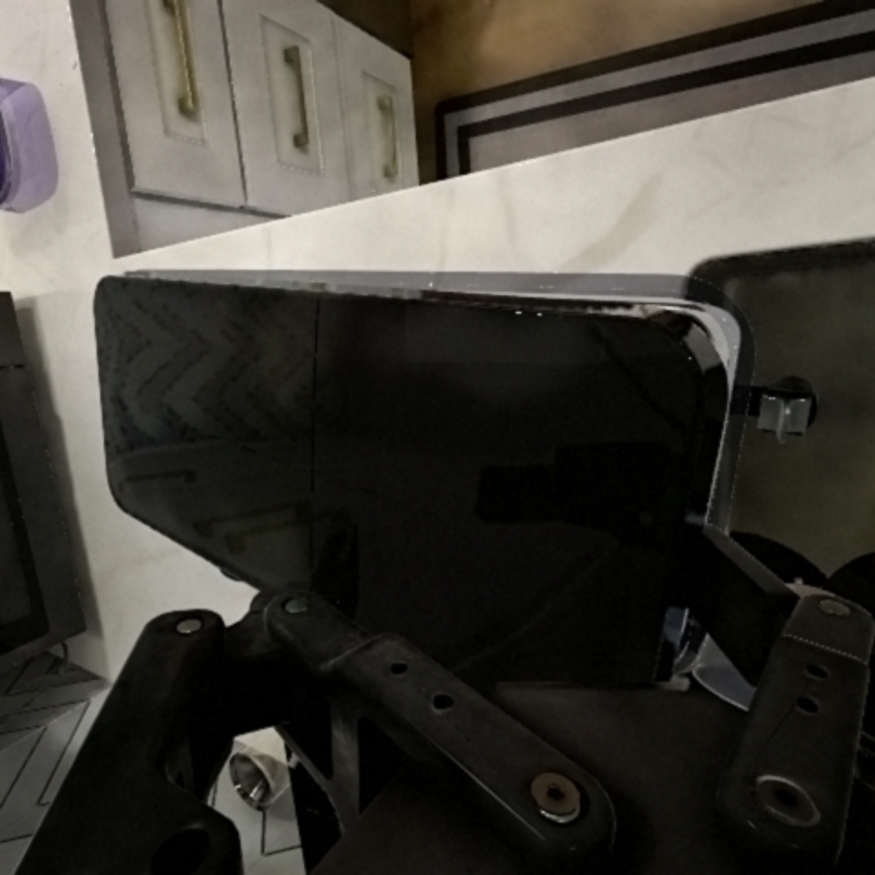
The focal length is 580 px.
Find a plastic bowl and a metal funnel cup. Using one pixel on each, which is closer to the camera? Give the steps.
Plastic bowl: at (35, 186), depth ≈ 72.7 cm
Metal funnel cup: at (261, 799), depth ≈ 63.5 cm
Compare the depths: 63.5 < 72.7
Closer to the camera: metal funnel cup
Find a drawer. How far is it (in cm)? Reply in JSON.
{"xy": [380, 124], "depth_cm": 120.1}
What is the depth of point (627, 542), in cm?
14.2
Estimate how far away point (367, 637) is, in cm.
9.8
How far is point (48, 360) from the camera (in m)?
0.84
